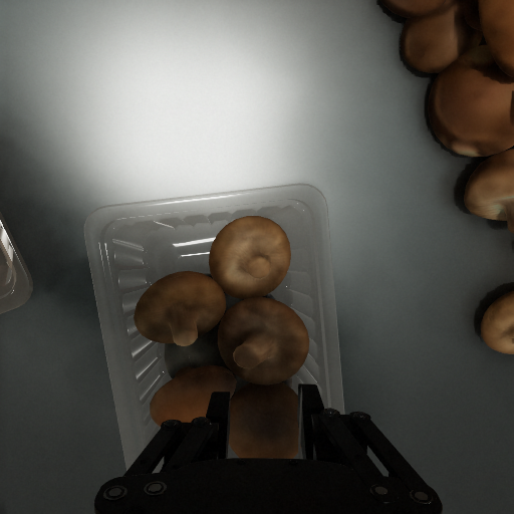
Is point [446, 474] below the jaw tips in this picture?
yes
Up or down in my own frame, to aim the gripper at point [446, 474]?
down
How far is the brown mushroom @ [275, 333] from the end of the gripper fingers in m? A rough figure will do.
0.07
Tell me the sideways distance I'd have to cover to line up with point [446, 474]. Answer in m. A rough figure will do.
right: 0.12
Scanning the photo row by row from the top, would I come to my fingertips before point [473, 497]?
yes
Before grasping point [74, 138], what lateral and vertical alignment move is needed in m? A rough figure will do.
left: 0.10, up: 0.11
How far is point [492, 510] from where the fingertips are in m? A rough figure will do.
0.23
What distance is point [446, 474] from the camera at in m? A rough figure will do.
0.33
